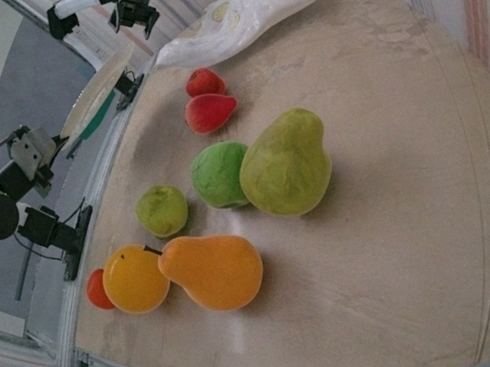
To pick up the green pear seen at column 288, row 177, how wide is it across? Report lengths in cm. About 7 cm.
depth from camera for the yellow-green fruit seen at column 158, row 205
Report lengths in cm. About 28 cm.
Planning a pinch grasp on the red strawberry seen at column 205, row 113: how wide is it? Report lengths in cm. About 7 cm.
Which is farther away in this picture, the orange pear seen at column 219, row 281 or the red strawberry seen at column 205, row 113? The red strawberry.
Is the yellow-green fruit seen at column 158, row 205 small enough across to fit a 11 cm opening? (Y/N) Y.
